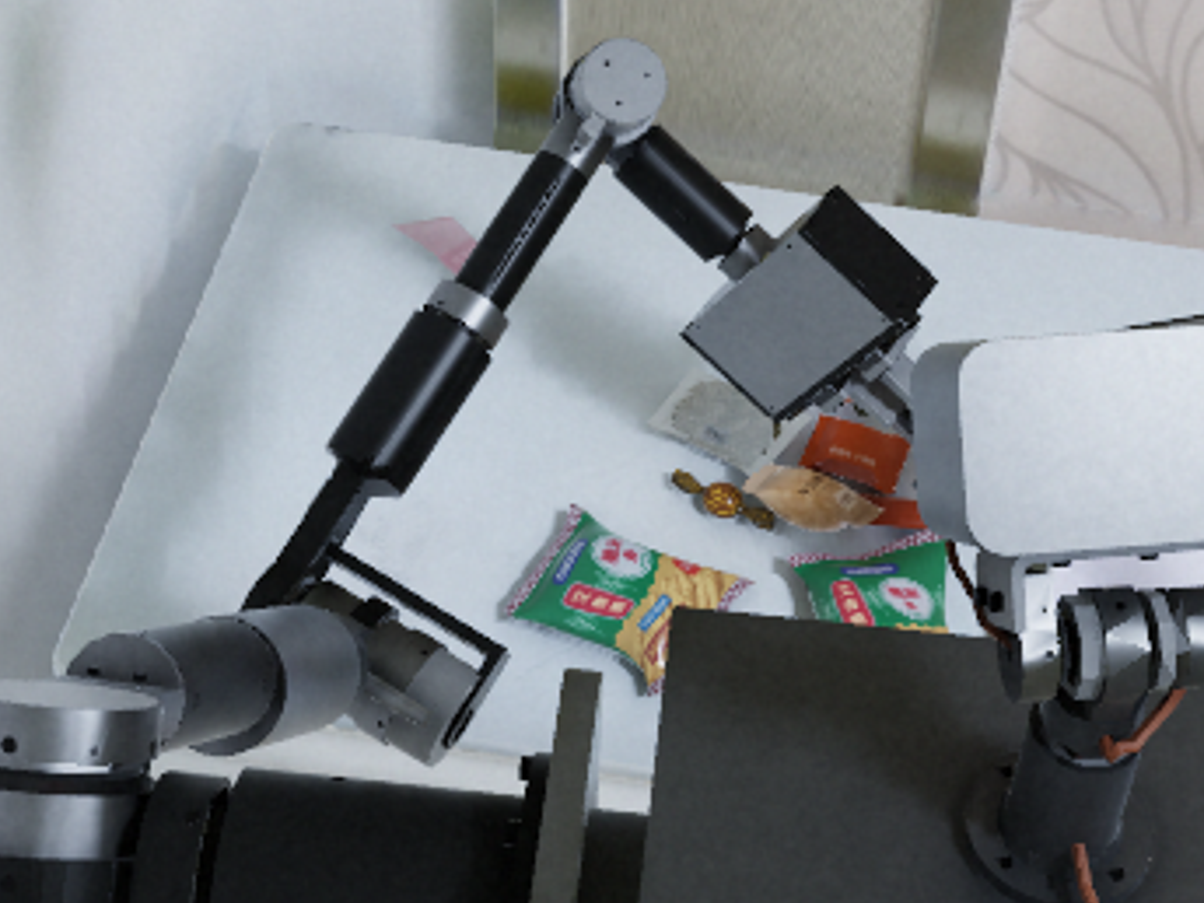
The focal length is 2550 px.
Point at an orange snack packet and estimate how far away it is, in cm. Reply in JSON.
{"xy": [845, 442], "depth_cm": 169.8}
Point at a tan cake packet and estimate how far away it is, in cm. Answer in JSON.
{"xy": [813, 498], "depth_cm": 162.3}
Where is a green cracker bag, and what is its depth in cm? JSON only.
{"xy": [610, 586], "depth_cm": 158.4}
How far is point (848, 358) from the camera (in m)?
1.503
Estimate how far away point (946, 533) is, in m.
0.851
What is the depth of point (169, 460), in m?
1.704
